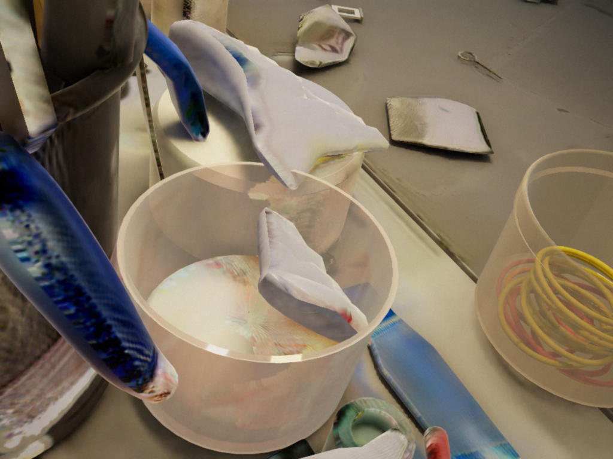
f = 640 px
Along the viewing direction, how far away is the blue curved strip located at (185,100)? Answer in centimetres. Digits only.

17.8

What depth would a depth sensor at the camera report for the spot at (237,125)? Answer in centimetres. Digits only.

20.0

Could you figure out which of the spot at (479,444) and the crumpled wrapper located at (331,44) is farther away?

crumpled wrapper located at (331,44)

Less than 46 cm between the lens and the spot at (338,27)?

Yep

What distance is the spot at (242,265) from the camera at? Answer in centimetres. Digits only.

18.6

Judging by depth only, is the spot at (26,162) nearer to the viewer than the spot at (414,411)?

Yep

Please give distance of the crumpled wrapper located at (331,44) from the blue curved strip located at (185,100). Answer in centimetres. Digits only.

15.5

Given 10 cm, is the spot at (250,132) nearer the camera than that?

Nope

